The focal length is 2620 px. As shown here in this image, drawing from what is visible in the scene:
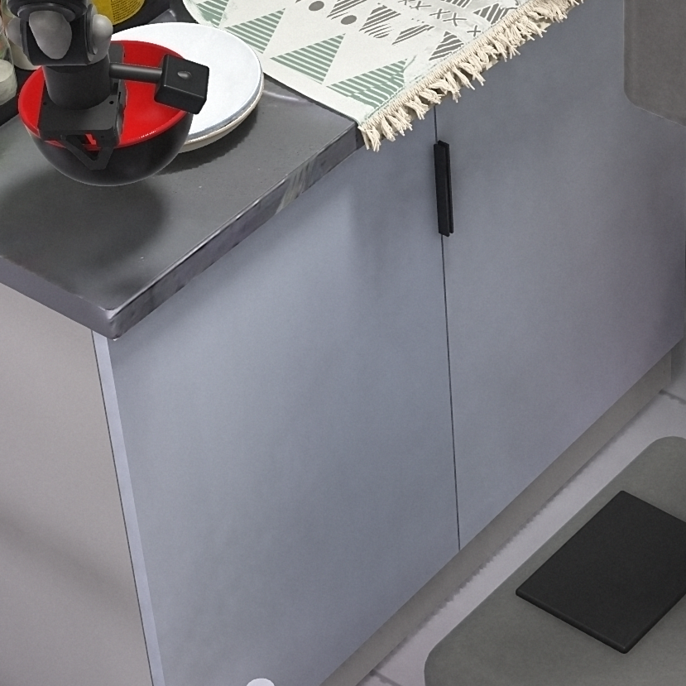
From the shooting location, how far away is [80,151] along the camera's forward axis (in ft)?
7.513

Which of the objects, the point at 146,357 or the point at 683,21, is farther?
the point at 146,357

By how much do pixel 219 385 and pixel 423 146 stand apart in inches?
13.40

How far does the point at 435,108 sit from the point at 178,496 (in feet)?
1.567

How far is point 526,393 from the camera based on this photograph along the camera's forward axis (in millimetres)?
3076

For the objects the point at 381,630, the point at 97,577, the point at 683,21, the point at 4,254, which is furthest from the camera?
the point at 381,630

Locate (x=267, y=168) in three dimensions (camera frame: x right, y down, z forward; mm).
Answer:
(-72, -166, 2499)

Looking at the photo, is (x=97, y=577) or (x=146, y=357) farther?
(x=97, y=577)

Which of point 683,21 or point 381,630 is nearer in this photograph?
point 683,21

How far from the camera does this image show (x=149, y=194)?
2.481m

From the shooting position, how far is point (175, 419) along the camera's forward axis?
8.280 feet

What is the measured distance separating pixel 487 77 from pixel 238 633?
0.640 metres

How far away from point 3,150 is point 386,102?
376 millimetres

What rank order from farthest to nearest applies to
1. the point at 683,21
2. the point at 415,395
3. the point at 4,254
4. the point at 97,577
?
the point at 415,395 > the point at 97,577 > the point at 4,254 > the point at 683,21

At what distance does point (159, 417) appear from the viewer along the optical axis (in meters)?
2.500

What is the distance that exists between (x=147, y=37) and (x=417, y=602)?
0.831m

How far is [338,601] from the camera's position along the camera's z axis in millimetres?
2911

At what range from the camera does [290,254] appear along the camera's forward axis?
8.431 ft

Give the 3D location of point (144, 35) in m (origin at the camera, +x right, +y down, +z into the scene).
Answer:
(-0.198, -0.306, 2.616)

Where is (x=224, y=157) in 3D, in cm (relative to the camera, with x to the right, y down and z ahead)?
(-11.4, -17.8, 251.6)

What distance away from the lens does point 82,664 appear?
2791mm

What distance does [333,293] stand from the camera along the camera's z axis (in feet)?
8.727

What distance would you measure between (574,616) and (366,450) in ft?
0.942
